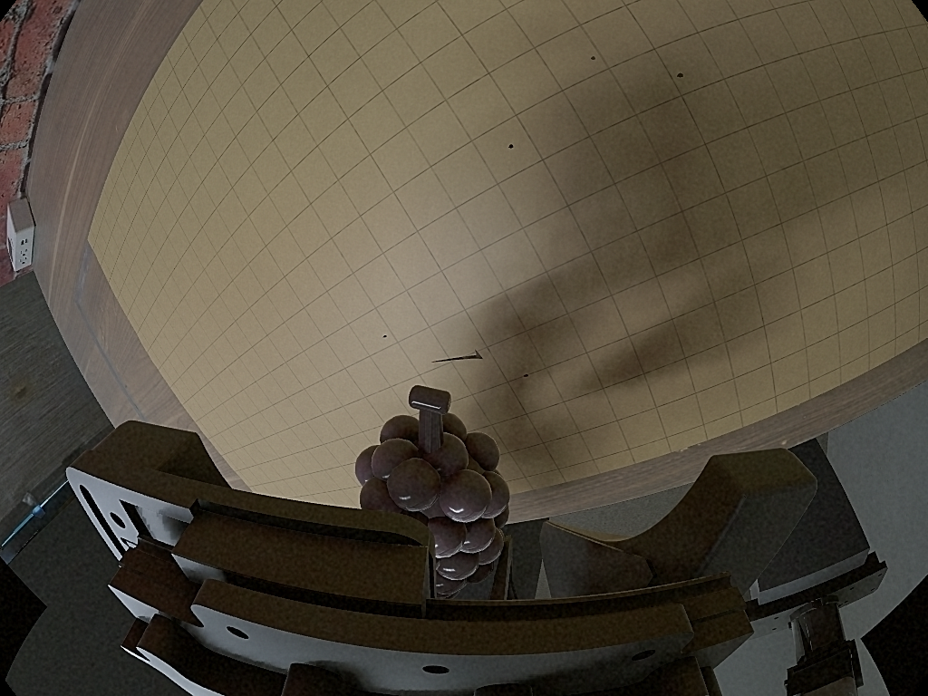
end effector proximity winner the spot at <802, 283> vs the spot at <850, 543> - the spot at <802, 283>
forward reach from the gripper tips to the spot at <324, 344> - 5.1 inches
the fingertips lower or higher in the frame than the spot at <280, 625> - higher
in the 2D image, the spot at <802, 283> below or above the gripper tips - above
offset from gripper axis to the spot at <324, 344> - 3.7 inches left, 1.1 inches up
